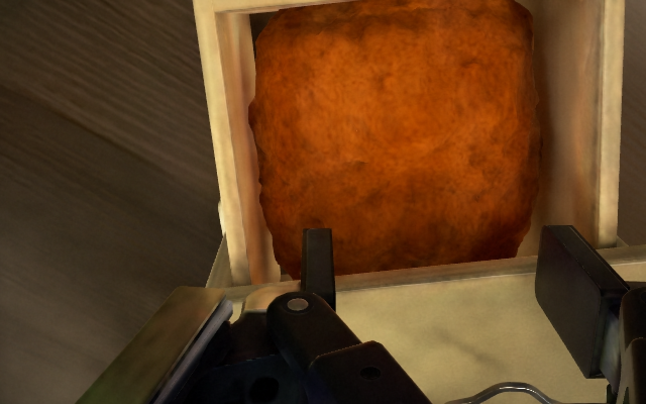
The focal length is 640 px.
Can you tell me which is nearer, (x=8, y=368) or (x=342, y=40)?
(x=342, y=40)

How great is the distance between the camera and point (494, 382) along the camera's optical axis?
18.8 cm

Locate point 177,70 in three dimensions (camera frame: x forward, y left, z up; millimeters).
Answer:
(265, 60, 54)

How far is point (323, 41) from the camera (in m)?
0.197

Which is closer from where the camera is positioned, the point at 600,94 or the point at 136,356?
the point at 136,356

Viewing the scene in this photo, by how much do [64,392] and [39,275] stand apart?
0.065m

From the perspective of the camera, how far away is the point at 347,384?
0.093 m

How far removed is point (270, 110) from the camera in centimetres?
20.8

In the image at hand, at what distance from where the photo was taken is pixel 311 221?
0.695 ft

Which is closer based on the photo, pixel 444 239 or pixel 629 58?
pixel 444 239

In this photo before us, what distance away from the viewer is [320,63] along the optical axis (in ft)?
0.647

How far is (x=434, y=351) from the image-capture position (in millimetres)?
184

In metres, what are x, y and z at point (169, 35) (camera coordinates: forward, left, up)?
(0.260, 0.062, 0.067)

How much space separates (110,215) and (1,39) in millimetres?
84

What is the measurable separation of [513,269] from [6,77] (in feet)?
0.705

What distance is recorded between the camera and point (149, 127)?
27.3 centimetres

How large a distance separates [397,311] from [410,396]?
0.298 feet
